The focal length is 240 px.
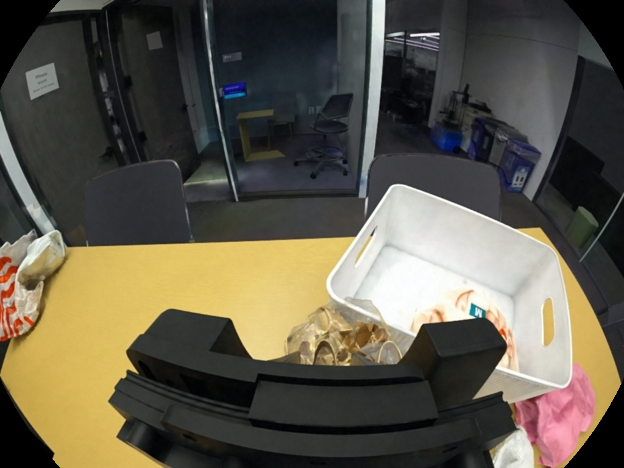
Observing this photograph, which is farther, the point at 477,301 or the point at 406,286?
the point at 406,286

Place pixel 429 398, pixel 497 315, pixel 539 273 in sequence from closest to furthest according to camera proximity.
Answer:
pixel 429 398
pixel 497 315
pixel 539 273

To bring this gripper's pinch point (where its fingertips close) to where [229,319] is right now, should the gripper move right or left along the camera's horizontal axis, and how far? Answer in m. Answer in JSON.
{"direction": "left", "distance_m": 0.027}

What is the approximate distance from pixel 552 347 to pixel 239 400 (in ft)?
1.445

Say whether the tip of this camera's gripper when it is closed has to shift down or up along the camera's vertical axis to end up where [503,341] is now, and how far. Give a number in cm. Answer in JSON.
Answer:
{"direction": "up", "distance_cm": 5.9}

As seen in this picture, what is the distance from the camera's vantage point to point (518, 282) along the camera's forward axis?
1.219 feet

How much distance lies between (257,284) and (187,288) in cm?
15.7

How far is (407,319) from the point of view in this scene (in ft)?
1.289

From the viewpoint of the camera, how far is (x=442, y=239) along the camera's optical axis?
1.449ft

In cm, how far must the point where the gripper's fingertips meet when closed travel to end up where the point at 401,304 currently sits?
32.2

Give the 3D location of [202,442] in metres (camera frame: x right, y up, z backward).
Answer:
(-0.017, -0.032, -0.024)

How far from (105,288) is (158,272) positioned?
17.8 cm

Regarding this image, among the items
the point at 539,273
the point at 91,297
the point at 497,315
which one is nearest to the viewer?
the point at 497,315

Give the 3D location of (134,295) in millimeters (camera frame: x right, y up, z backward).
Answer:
(-412, -142, -429)

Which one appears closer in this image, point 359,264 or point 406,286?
point 359,264

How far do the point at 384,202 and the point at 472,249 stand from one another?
0.720 feet

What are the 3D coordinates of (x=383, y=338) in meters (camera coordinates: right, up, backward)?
(0.057, -0.083, -0.169)

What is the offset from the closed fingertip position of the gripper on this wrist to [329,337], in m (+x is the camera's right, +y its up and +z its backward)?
(0.006, -0.006, -0.044)

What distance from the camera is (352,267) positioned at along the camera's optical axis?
0.349m

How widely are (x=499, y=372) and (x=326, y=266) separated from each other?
1.241 ft

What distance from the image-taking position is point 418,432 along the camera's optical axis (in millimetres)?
22

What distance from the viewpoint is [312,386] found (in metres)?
0.033

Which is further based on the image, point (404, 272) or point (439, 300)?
point (404, 272)

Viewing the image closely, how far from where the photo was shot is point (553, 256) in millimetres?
287

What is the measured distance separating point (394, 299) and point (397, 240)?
0.471ft

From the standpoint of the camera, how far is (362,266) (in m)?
0.409

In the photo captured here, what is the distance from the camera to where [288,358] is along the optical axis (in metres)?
0.110
